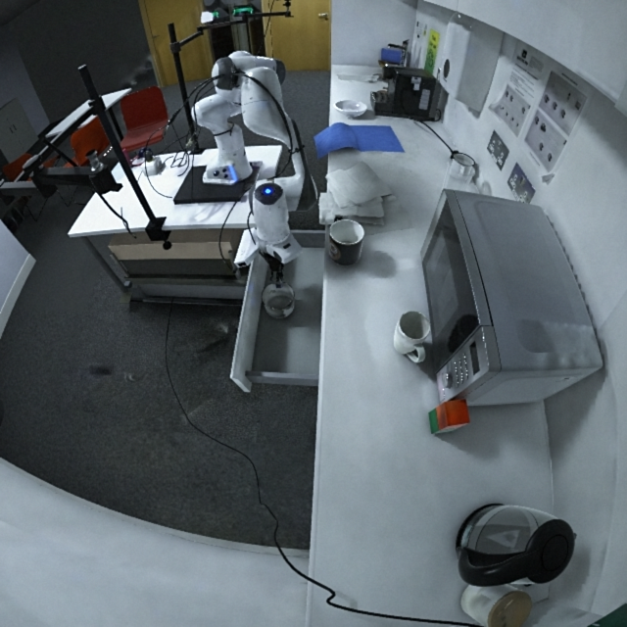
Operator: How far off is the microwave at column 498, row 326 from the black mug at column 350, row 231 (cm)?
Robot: approx. 49.7 cm
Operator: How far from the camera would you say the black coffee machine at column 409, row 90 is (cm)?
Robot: approx. 118.6 cm
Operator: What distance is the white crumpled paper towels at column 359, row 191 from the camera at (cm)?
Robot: approx. 98.5 cm
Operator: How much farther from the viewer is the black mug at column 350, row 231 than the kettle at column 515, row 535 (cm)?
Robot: approx. 49.6 cm
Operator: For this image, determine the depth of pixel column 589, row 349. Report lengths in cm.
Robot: approx. 43.7 cm
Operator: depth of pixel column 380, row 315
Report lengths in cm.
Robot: approx. 77.1 cm
